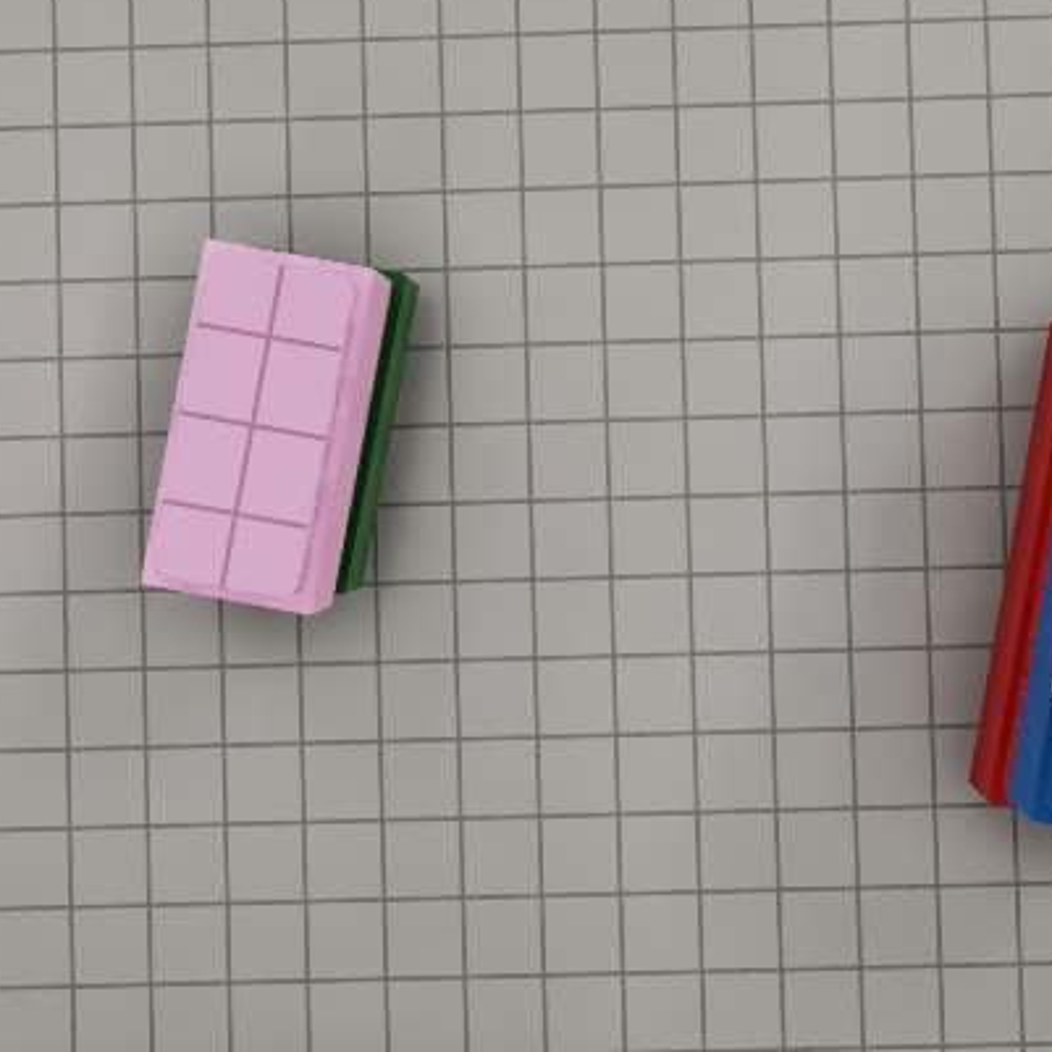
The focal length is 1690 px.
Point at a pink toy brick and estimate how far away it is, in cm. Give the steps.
Location: (282, 316)
Edges: (234, 600), (299, 255)
Size in the image = sqrt((299 - 234)^2 + (600 - 255)^2) = 351 px
Actual size: about 3.1 cm
Depth = focal length * actual size / size in the image = 1690 * 3.1 / 351 = 14.9 cm
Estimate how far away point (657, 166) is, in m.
0.173
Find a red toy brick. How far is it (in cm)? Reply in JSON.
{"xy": [1050, 481], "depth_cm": 16.2}
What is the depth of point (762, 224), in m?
0.173
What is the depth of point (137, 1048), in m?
0.171
